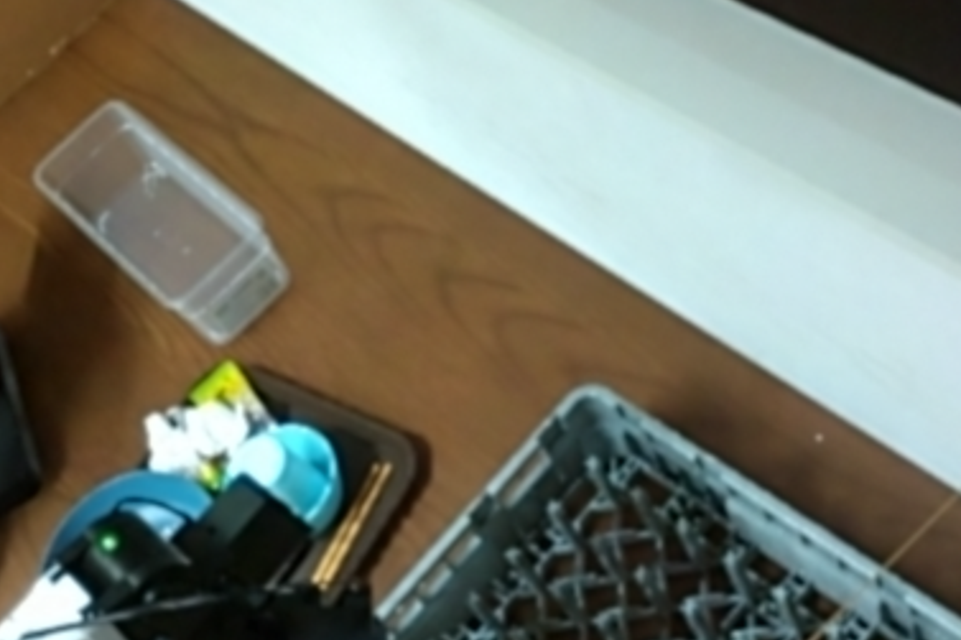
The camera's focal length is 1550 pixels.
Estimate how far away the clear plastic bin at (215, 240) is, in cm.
165.9
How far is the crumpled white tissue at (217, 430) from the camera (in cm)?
159.9
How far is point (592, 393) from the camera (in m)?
1.370
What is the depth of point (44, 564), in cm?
154.7
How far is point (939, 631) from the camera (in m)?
1.210
